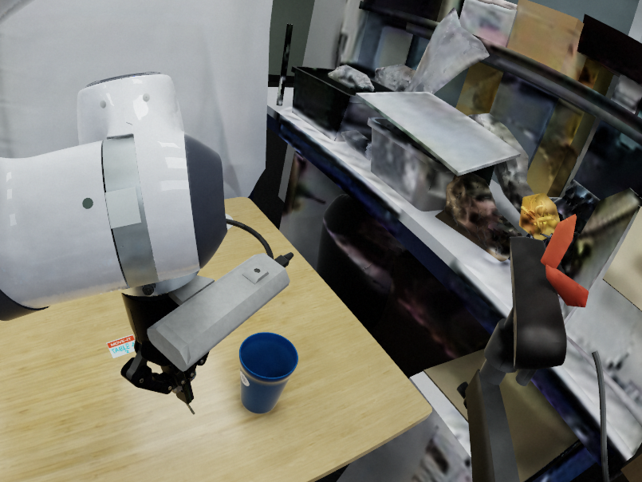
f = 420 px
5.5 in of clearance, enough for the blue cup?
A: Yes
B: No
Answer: A
